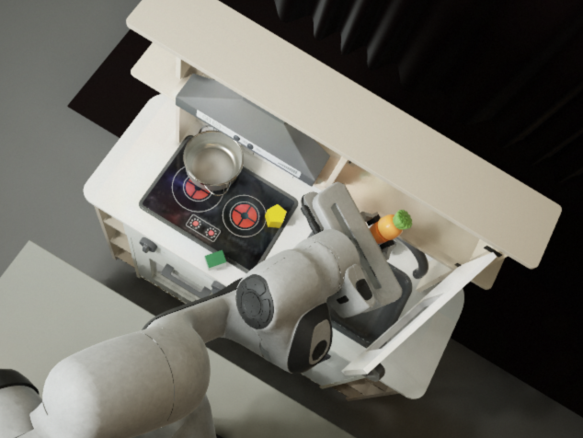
[request] What is the Euclidean distance between the yellow block at x=277, y=219 and the microwave door at x=376, y=351?
[reply] 0.43 m
[request] From the green block at x=211, y=261, how far is the surface at x=352, y=431?
[reply] 0.80 m
[request] Give me the depth of the yellow block at x=277, y=219.
[reply] 1.30 m
[request] What depth does the camera see the surface at x=51, y=40 at?
[reply] 1.98 m
[request] Using depth, how far is the silver pot at x=203, y=167 from the toy carrot at x=390, y=226?
[reply] 0.50 m
